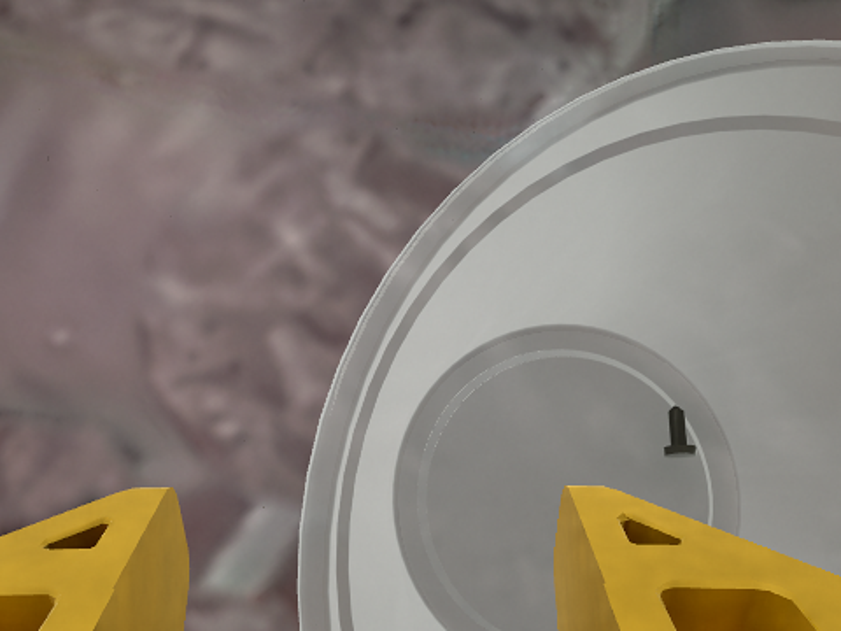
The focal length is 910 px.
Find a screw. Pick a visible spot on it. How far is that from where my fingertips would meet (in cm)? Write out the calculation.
Where the fingertips would meet: at (370, 511), depth ≈ 9.8 cm
Screw: at (678, 416), depth ≈ 21.6 cm
Ahead = object depth − fingertip depth = 21.6 − 9.8 = 11.8 cm
Right of the fingertips ≈ 7.0 cm
Down from the fingertips ≈ 0.3 cm
Straight-line distance = √(ahead² + right² + down²) = √(11.8² + 7.0² + 0.3²) = 13.7 cm
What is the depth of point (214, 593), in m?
0.212
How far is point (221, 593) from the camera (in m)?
0.212
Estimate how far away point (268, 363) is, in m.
0.220
